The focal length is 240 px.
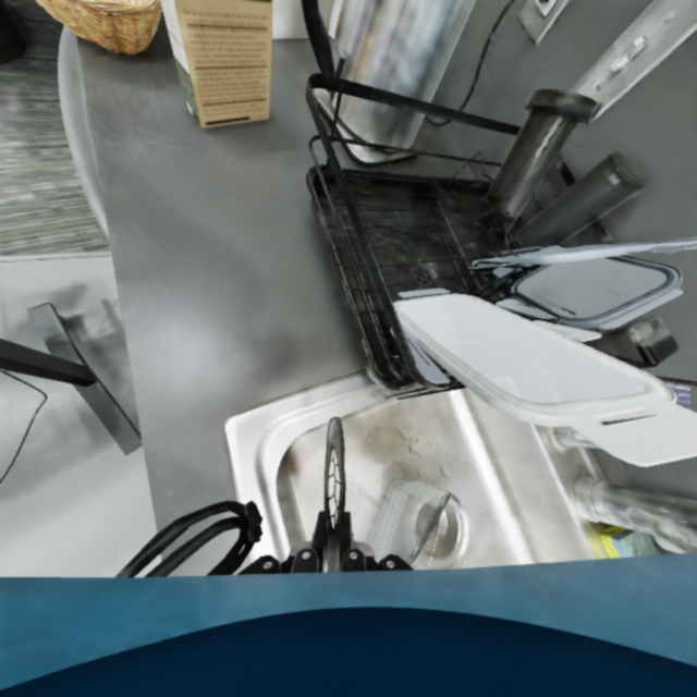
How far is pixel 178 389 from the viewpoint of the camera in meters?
0.217

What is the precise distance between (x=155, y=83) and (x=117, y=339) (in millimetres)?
956

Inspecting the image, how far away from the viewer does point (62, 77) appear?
13.55 inches

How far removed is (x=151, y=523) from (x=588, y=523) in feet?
3.854

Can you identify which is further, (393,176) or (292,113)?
(292,113)

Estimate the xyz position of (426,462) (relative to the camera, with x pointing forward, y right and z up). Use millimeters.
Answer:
(416, 137, -201)

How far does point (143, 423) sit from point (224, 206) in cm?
25.2

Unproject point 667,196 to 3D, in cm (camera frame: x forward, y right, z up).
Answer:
(29.7, 40.1, 19.1)

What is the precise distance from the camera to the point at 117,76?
287 millimetres

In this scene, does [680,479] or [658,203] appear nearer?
[658,203]

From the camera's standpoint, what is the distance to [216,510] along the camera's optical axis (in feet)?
0.314

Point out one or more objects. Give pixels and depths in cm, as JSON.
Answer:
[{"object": "container lid", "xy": [571, 255], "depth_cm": 20.7}, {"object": "tilted black cup", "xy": [515, 175], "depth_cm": 31.4}, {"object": "plastic lid", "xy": [522, 373], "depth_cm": 14.4}]

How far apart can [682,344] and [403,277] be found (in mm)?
378

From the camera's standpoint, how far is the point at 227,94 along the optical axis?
293mm

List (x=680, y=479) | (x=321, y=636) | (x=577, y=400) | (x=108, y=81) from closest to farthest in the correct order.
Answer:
1. (x=321, y=636)
2. (x=577, y=400)
3. (x=108, y=81)
4. (x=680, y=479)

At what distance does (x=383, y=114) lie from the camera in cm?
34.3

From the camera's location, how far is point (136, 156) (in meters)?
0.267

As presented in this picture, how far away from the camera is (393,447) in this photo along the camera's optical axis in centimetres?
40.2
